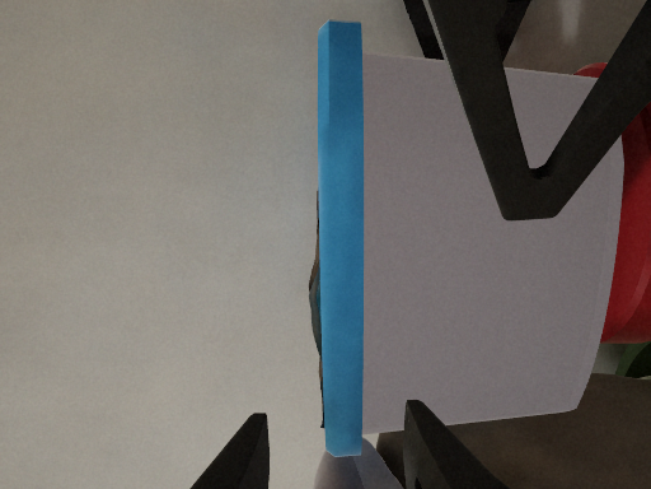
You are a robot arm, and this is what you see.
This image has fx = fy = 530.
Measured from the camera, point [4, 139] is 10.0 in away.
From the lens, point [115, 15] is about 8.9 in away.
The camera is separated from point [210, 117] by 9.7 in.
